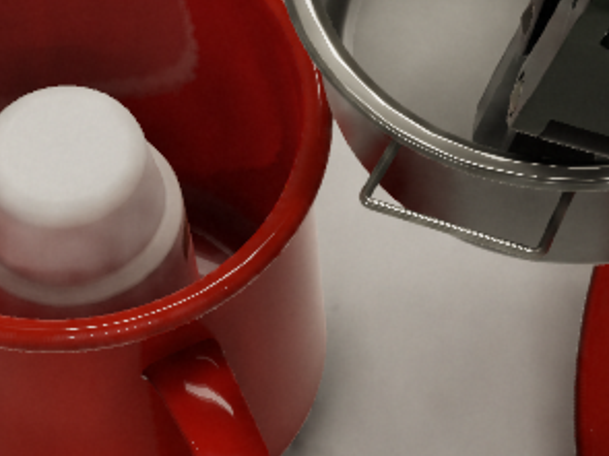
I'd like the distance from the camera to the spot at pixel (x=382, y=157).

around 35.6 inches

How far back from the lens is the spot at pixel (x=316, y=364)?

around 40.7 inches

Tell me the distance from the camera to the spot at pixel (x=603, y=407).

around 39.9 inches

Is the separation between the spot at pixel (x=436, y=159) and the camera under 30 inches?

no

